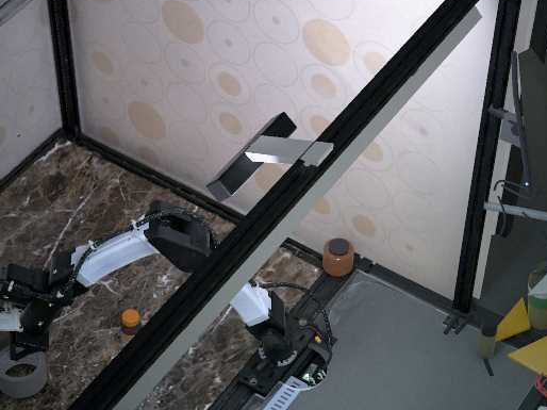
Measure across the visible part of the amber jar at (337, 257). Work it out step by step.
Physical span ≈ 6.1 cm
Endpoints: (323, 257), (353, 257)
Span in pixels = 353 − 323 = 30 px
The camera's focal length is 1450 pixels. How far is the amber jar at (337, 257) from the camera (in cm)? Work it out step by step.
Distance from the camera = focal length × physical span / span in pixels = 1450 × 6.1 / 30 = 294.8 cm
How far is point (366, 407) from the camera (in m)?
2.816
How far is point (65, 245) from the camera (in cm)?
307.2
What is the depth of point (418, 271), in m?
3.018
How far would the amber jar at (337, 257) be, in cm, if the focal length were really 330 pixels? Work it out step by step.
Distance from the camera = focal length × physical span / span in pixels = 330 × 6.1 / 30 = 67.1 cm
